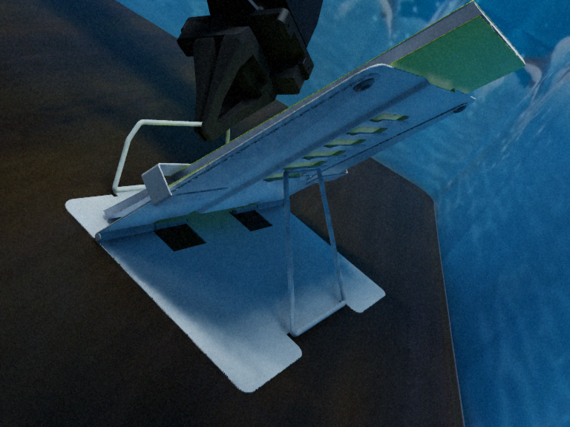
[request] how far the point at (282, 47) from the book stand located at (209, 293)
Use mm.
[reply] 223 millimetres
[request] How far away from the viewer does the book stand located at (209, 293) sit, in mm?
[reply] 319 millimetres
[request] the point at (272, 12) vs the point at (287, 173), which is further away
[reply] The point at (272, 12)
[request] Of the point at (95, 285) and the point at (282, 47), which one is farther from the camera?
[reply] The point at (282, 47)
